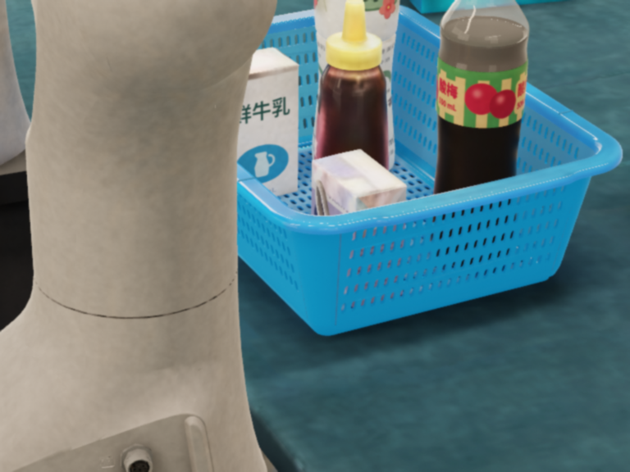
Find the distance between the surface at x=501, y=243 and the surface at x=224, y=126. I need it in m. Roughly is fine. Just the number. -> 0.4
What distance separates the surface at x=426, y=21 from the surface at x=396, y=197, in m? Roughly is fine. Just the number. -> 0.3
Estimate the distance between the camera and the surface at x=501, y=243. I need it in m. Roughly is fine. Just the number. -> 1.3
